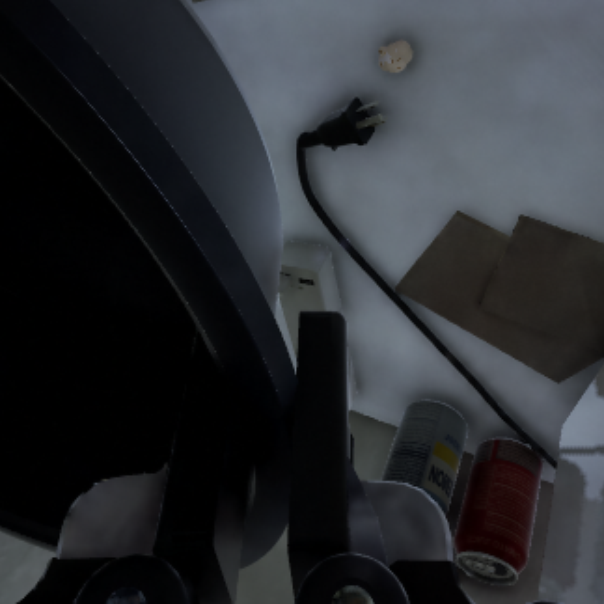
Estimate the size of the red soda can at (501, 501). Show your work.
Physical size: about 13.0 cm
Edge pixels: (482, 581), (517, 440)
Apparent size = sqrt((517 - 482)^2 + (581 - 440)^2) = 145 px
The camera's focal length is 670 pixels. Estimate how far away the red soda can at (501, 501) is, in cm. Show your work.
Depth = focal length * physical size / apparent size = 670 * 13.0 / 145 = 60.1 cm
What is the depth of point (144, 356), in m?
0.19
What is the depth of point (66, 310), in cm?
19.3
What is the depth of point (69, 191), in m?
0.15
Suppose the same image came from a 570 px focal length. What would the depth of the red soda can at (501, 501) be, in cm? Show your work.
Depth = focal length * physical size / apparent size = 570 * 13.0 / 145 = 51.1 cm
